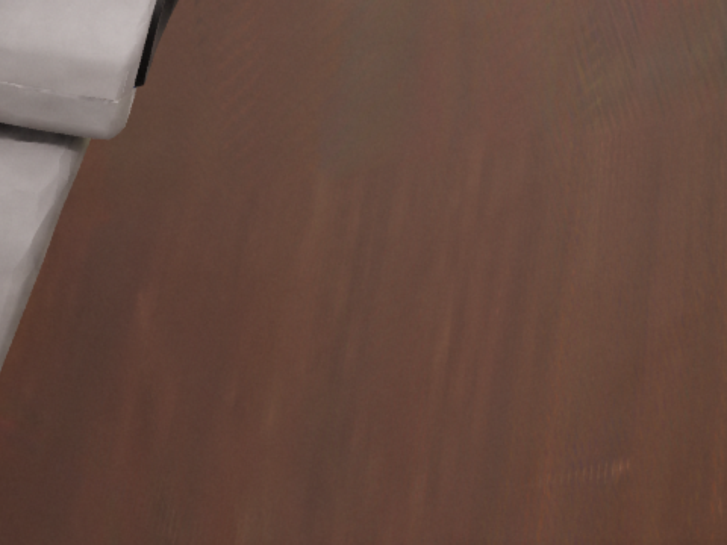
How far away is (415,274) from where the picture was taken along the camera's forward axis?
105.5 cm

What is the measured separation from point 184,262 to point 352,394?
7.5 cm

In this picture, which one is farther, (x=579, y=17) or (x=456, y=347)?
(x=579, y=17)

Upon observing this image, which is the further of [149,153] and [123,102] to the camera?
[149,153]

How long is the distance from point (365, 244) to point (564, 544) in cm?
13.7

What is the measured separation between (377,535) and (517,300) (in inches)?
4.76

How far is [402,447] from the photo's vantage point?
3.277ft

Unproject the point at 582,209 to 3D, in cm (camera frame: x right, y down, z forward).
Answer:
(7.6, -2.2, 109.4)

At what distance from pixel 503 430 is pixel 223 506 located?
10.2cm

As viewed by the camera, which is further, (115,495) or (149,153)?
(149,153)

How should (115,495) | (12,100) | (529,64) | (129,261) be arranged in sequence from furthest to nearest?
(529,64) > (129,261) > (115,495) > (12,100)

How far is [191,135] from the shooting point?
1.081 meters

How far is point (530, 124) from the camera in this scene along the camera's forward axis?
1120 millimetres

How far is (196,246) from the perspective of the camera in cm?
104.4

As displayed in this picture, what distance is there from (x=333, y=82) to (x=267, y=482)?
19.2 centimetres

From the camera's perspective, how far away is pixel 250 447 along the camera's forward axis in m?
0.986

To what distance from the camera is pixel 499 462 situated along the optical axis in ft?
3.289

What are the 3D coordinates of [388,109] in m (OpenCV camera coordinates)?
(0.009, -0.058, 1.110)

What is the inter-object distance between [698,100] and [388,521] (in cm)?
25.0

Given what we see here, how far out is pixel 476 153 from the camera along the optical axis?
1103 millimetres

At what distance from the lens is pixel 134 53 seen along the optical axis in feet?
1.486

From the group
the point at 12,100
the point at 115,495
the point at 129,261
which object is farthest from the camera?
the point at 129,261

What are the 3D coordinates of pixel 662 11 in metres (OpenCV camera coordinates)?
(0.113, -0.099, 1.180)
